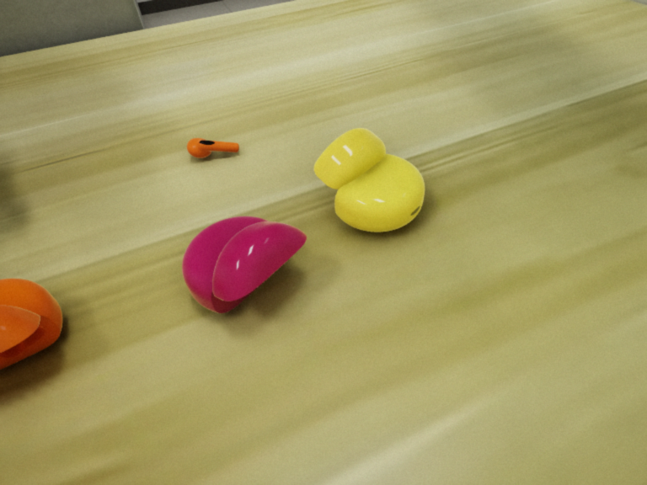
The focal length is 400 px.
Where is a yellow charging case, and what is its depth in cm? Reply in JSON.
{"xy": [368, 193], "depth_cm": 19.6}
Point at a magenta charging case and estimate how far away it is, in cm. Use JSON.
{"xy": [241, 242], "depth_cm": 15.5}
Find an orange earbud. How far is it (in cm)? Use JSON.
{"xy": [197, 151], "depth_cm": 25.8}
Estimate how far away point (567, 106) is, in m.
0.29
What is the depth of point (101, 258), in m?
0.21
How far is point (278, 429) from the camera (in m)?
0.14
